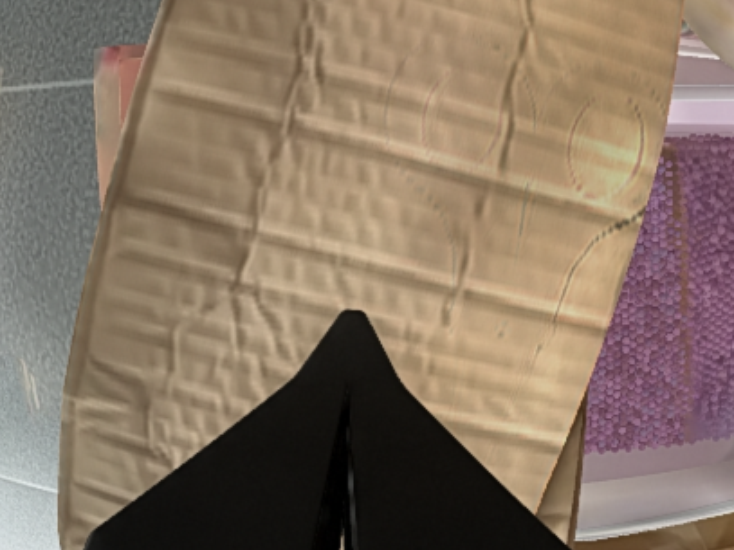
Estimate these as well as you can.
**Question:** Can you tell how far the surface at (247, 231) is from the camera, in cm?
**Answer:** It's roughly 12 cm from the lens.

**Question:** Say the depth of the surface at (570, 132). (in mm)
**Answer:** Its depth is about 117 mm.

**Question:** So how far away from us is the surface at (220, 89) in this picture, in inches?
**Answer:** About 5 in from the camera.

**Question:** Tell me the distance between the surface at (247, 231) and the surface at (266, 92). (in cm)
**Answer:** Straight line: 3 cm.

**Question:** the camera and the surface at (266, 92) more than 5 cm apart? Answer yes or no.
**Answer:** yes

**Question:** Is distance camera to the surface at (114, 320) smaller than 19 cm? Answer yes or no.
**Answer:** yes

